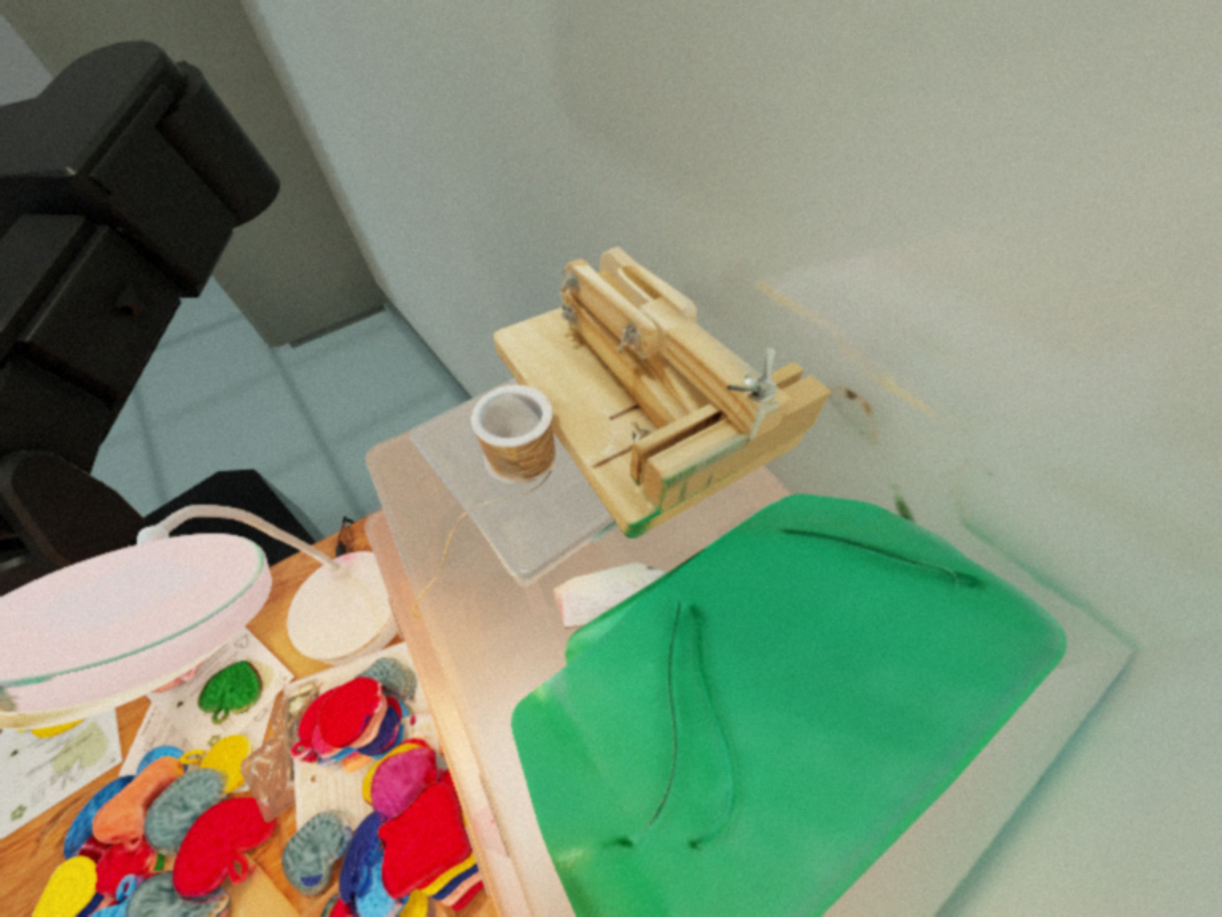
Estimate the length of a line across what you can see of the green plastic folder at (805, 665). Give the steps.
Real size ≈ 26.7 cm
Opposite edges: (570, 904), (935, 533)
Apparent size = √((935 − 570)² + (904 − 533)²) = 520 px
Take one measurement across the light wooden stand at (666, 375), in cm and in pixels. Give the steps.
Real size ≈ 17.4 cm
Opposite edges: (587, 262), (738, 478)
Apparent size = √((738 − 587)² + (478 − 262)²) = 264 px
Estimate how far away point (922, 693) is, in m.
0.23
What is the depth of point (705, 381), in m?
0.25
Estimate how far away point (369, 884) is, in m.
0.29
